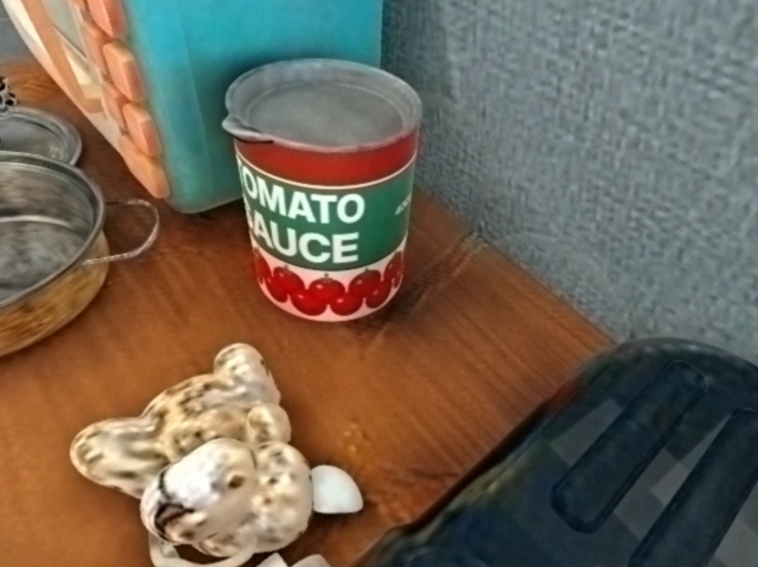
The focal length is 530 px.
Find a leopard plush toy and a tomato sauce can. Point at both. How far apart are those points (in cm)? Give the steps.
Leopard plush toy: at (227, 482), depth ≈ 13.4 cm
Tomato sauce can: at (323, 230), depth ≈ 18.2 cm
Difference in the image plane ≈ 7.3 cm
Depth difference = 18.2 - 13.4 = 4.8 cm
Straight-line distance = sqrt(difference in the image plane^2 + depth difference^2) = sqrt(7.3^2 + 4.8^2) = 8.7 cm
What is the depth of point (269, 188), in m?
0.174
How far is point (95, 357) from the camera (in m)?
0.195
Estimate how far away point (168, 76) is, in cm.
17.6
